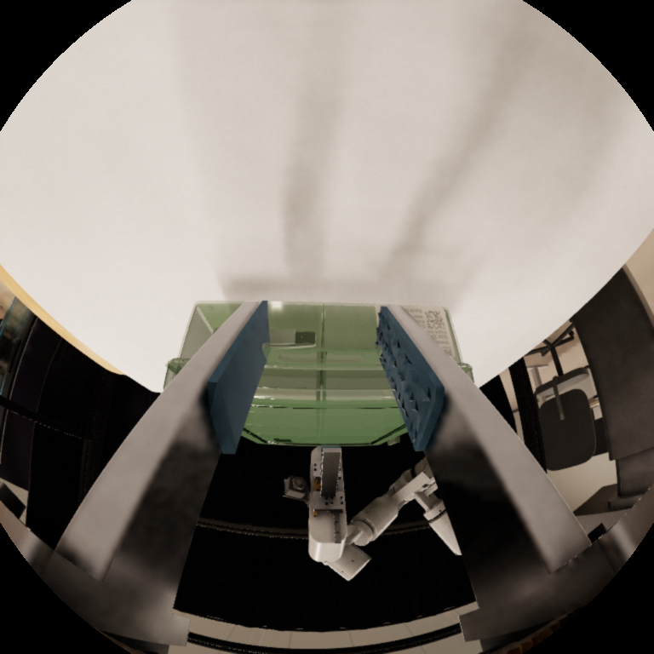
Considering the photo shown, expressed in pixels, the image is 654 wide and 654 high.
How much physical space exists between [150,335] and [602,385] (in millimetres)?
589

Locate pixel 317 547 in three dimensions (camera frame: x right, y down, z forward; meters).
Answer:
(-0.012, 0.263, 0.237)

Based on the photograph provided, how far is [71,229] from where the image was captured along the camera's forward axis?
0.288 ft

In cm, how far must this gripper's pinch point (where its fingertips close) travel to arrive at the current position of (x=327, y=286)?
5.0

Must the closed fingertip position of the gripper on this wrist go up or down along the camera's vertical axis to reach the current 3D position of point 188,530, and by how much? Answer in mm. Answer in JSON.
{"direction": "down", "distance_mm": 34}

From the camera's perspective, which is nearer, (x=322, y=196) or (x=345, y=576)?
(x=322, y=196)

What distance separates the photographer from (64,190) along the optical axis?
0.221 feet

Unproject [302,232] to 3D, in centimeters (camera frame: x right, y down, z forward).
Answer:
(-1.1, -4.1, 11.0)

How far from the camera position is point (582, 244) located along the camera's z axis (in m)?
0.098

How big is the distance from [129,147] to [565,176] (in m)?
0.181

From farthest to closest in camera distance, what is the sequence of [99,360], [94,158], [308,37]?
1. [99,360]
2. [94,158]
3. [308,37]

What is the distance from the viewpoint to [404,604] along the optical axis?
0.664 m

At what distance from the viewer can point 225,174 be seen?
82 millimetres

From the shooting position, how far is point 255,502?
0.942 meters

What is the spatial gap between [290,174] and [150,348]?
215 mm

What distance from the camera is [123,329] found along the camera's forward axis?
0.180 meters

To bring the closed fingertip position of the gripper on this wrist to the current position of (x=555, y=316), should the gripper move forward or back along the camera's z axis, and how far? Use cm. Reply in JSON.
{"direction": "forward", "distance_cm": 6.8}

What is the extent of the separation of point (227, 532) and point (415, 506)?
839 mm

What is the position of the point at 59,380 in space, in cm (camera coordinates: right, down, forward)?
(-115.7, 23.0, 69.2)

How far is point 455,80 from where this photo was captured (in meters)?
0.049

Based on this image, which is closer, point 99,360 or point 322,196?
point 322,196

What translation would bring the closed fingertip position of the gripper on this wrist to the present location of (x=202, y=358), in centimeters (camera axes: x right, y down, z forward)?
(-2.6, 0.7, -4.4)

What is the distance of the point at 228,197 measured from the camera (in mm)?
92

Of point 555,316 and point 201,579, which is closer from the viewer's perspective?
point 555,316

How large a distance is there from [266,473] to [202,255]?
44.96 inches

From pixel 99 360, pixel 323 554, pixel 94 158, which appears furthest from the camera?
pixel 99 360

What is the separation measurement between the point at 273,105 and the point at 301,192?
0.037 m
